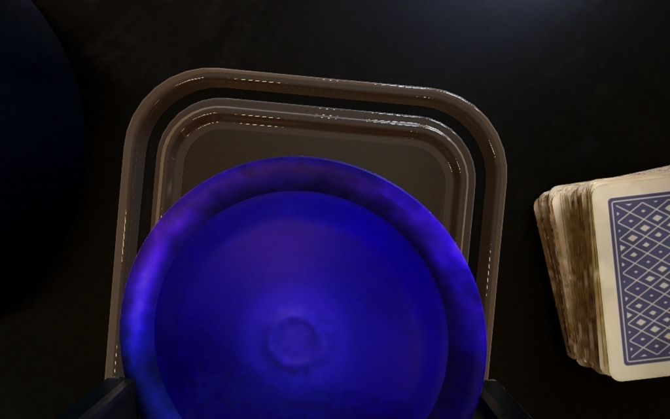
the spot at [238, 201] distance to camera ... 6.1 cm.
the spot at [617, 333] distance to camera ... 7.9 cm.
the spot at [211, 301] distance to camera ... 6.2 cm.
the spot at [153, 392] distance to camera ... 6.3 cm.
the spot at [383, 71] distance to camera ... 9.5 cm.
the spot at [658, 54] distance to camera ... 9.5 cm.
